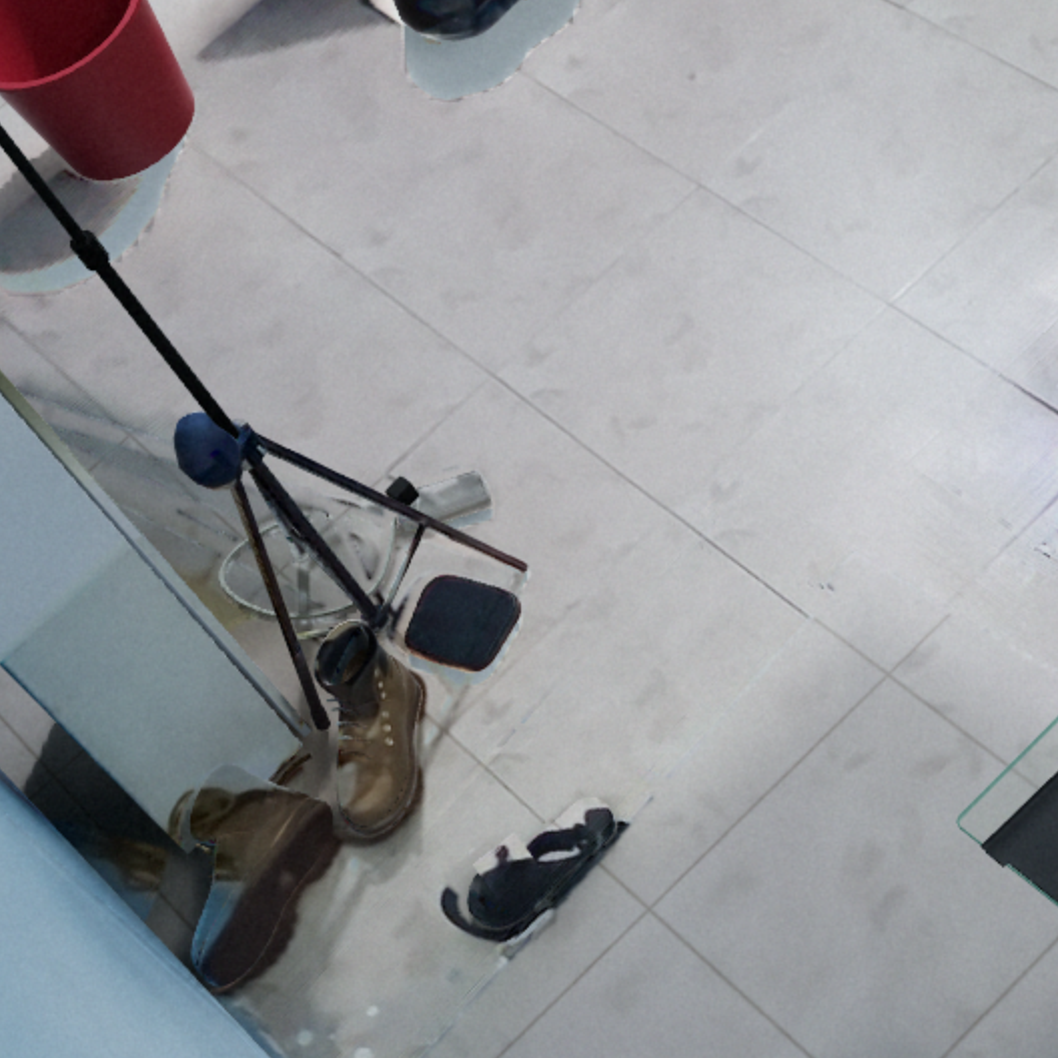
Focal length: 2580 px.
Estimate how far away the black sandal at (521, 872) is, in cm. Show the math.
True size ≈ 23.0 cm
Edges: (471, 912), (607, 805)
Apparent size = √((607 − 471)² + (912 − 805)²) = 173 px
Distance from the camera = focal length × true size / apparent size = 2580 × 23.0 / 173 = 343.0 cm
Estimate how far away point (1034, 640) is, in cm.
342.2
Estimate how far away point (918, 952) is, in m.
3.220
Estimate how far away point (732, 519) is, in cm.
369.2
